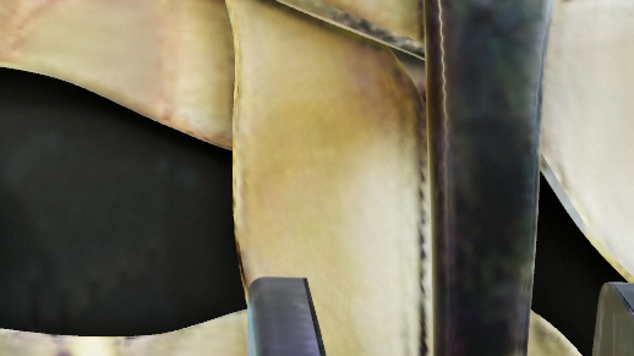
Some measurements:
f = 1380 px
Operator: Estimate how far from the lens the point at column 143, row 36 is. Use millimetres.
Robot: Around 324 millimetres.
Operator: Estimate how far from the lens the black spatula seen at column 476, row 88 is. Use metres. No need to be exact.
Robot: Around 0.31 metres.
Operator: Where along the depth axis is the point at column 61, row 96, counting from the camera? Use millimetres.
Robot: Around 332 millimetres.
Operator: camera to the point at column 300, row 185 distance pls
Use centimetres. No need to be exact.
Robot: Around 32 centimetres.
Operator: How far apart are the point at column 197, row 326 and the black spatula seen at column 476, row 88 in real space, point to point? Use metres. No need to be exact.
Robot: Around 0.08 metres.
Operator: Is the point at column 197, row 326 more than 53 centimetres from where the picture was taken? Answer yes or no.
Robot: No.
